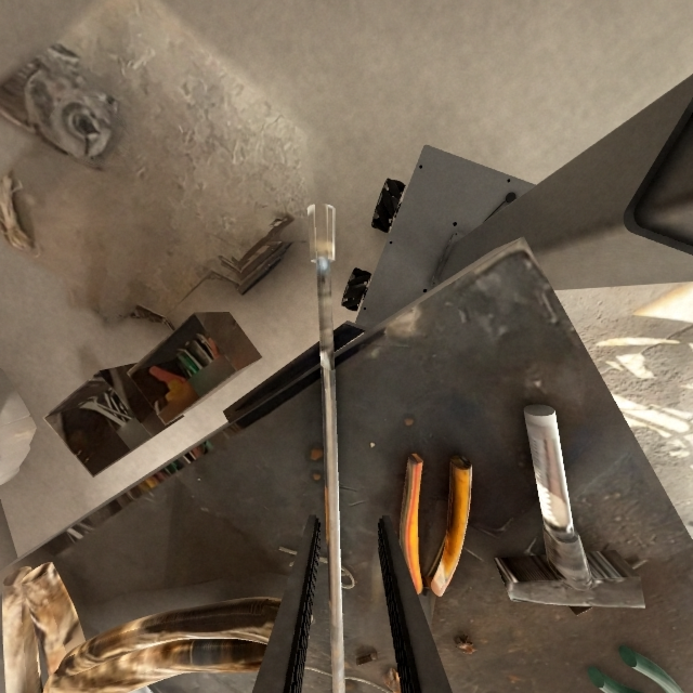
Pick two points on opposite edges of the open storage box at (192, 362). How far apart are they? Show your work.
True span ≈ 14.0 cm
Edges: (171, 333), (214, 392)
Span in the image = √((214 - 171)² + (392 - 333)²) = 73 px
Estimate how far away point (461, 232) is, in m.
0.71
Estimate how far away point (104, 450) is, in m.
0.55
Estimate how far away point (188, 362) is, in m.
0.52
